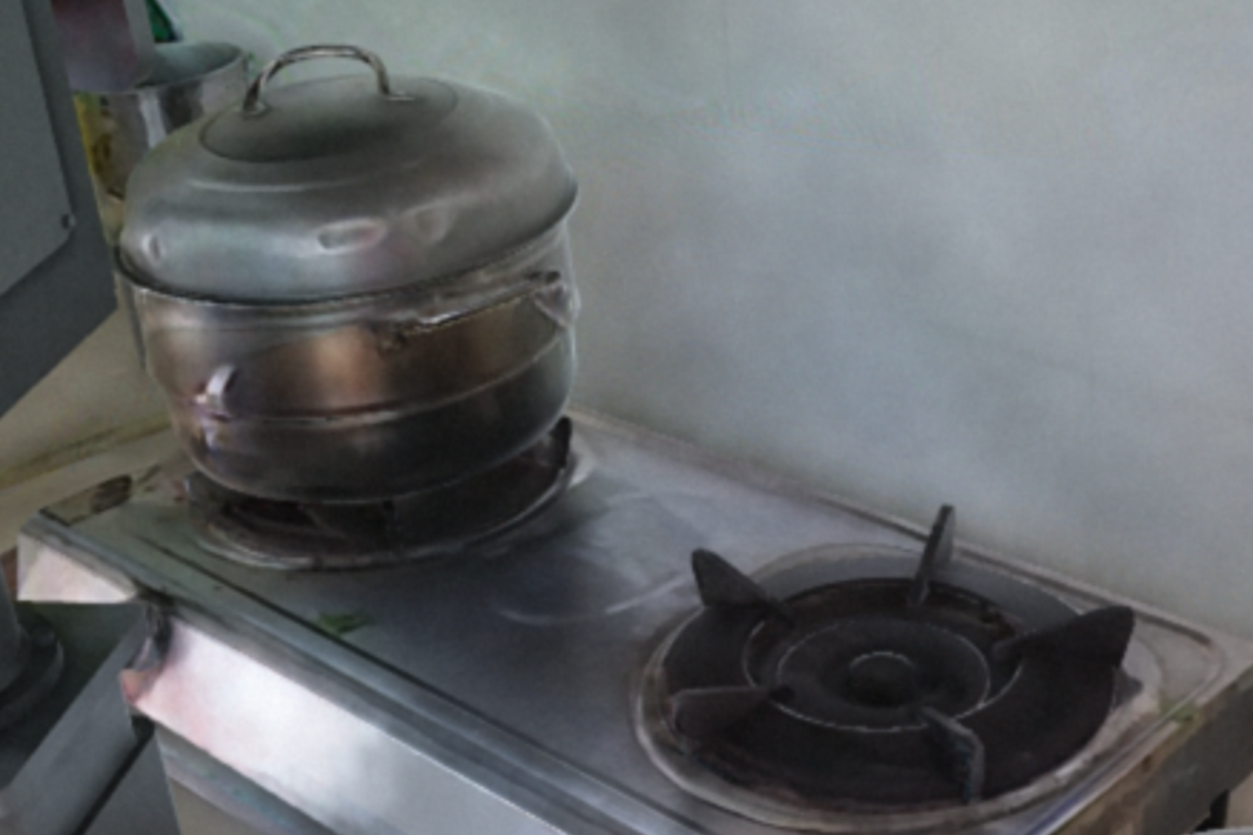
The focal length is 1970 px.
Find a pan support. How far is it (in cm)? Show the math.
Position in the image: (710, 702)
Endpoints: (658, 709), (1135, 622)
Apparent size = sqrt((1135 - 658)**2 + (709 - 622)**2) = 485 px
Actual size ~ 25.3 cm
Distance from the camera = focal length * actual size / apparent size = 1970 * 25.3 / 485 = 102.8 cm
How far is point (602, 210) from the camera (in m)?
1.47
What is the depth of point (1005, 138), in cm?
116.6
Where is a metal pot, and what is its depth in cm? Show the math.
Position in the image: (324, 361)
Endpoints: (146, 363), (574, 355)
Apparent size = sqrt((574 - 146)**2 + (363 - 355)**2) = 428 px
Actual size ~ 26.1 cm
Distance from the camera = focal length * actual size / apparent size = 1970 * 26.1 / 428 = 120.1 cm
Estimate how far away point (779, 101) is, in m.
1.29
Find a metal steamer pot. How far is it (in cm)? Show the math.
Position in the image: (264, 233)
Endpoints: (132, 173), (574, 173)
Apparent size = 574 - 132 = 442 px
Actual size ~ 26.3 cm
Distance from the camera = focal length * actual size / apparent size = 1970 * 26.3 / 442 = 117.2 cm
